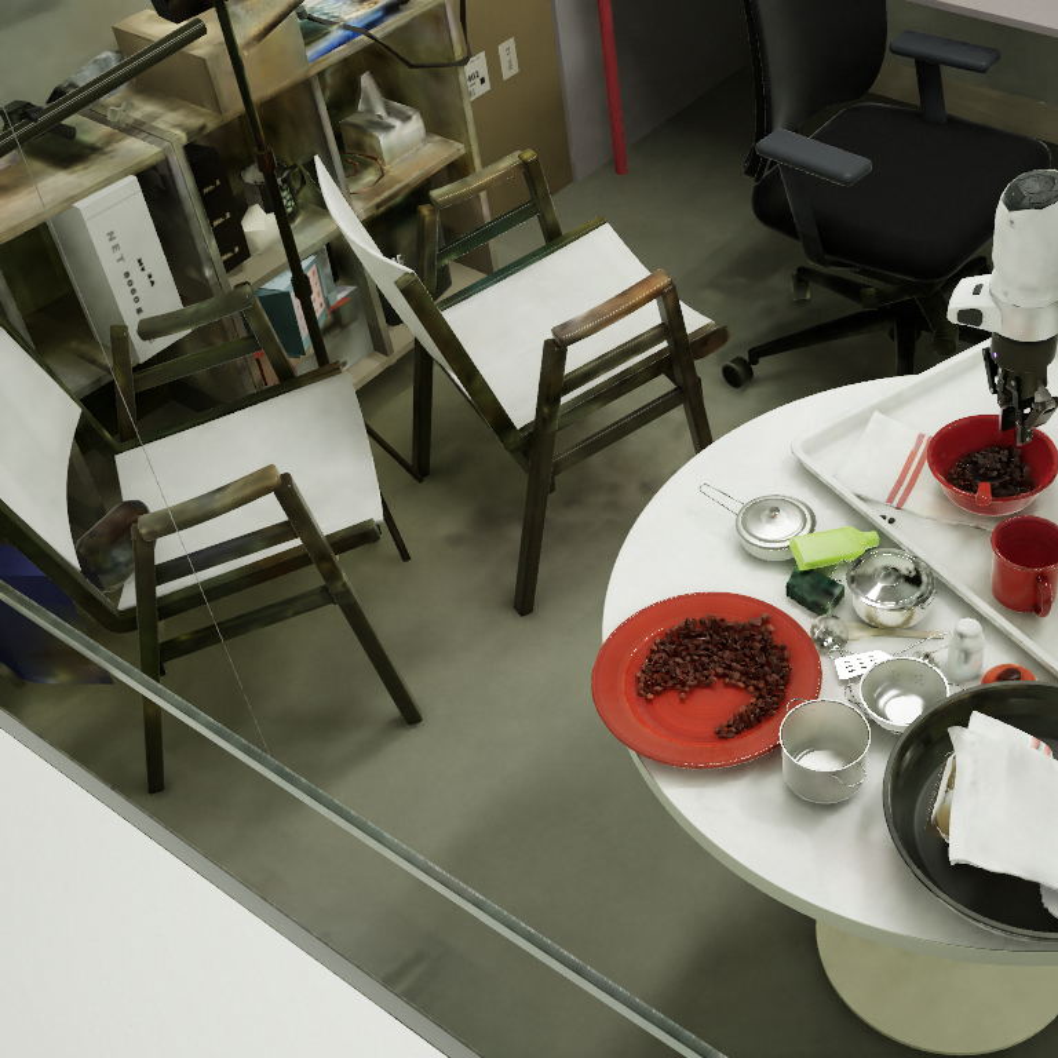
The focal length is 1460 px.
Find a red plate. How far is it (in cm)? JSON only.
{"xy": [623, 655], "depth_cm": 168.9}
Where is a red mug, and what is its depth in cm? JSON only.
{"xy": [1029, 558], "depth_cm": 176.3}
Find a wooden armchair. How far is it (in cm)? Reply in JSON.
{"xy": [520, 362], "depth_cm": 275.2}
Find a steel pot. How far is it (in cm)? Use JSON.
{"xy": [887, 616], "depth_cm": 170.0}
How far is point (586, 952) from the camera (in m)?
2.245
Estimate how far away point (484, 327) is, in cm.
280.4
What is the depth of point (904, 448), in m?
1.928
